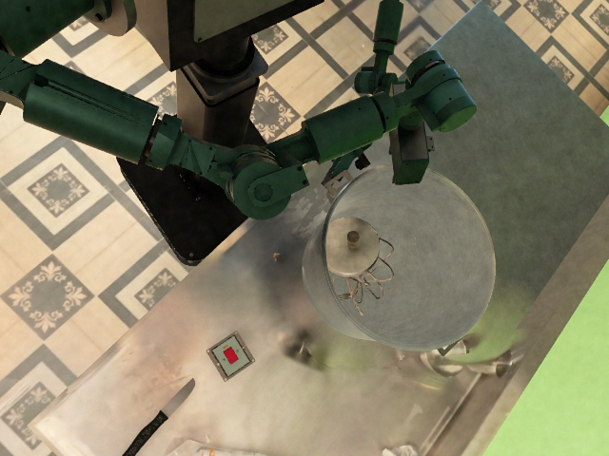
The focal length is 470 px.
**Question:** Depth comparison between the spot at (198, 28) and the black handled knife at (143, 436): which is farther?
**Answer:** the black handled knife at (143, 436)

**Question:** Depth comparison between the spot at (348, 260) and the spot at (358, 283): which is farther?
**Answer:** the spot at (358, 283)

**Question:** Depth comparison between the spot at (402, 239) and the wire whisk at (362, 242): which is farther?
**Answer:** the spot at (402, 239)

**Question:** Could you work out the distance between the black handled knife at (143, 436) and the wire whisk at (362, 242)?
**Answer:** 62.0 centimeters

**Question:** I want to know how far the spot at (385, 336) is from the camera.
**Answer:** 106.1 centimeters

